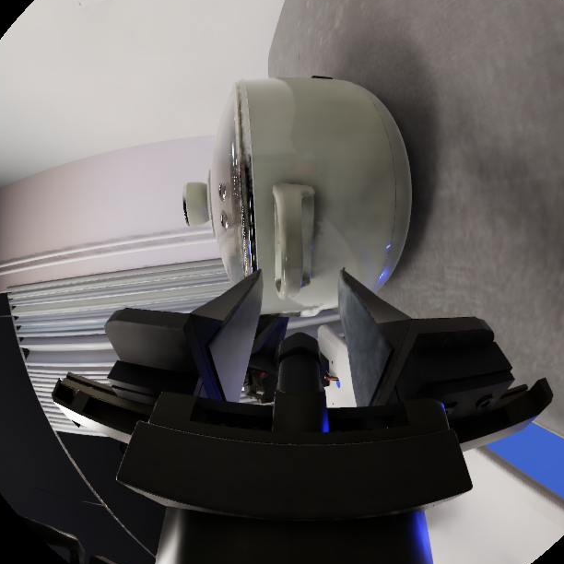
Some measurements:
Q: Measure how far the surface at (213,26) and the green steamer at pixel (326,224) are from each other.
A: 786 mm
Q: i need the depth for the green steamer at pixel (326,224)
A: 158 mm
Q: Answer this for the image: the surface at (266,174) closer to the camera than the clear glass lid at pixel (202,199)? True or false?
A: true
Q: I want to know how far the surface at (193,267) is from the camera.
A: 1363 mm
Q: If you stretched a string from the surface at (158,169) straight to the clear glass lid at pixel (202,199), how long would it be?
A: 1308 mm
